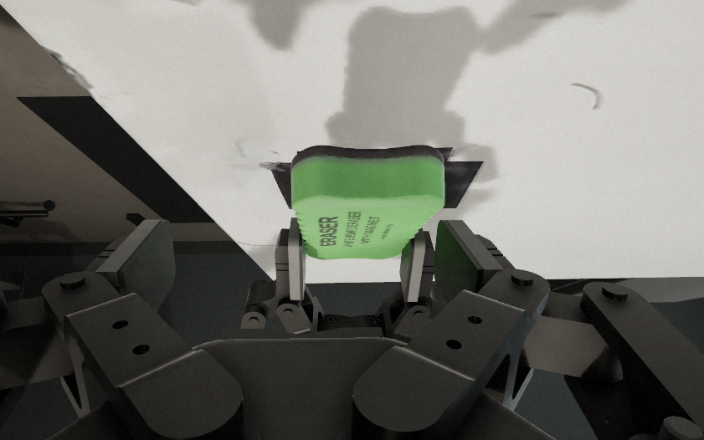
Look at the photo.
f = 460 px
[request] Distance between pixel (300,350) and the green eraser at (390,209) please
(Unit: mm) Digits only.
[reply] 91
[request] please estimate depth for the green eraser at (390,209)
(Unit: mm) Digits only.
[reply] 166
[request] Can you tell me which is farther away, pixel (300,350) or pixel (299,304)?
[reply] pixel (299,304)
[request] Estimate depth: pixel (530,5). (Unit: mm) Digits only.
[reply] 184
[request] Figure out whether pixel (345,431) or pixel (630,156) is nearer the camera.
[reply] pixel (345,431)
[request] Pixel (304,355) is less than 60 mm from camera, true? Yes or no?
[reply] no
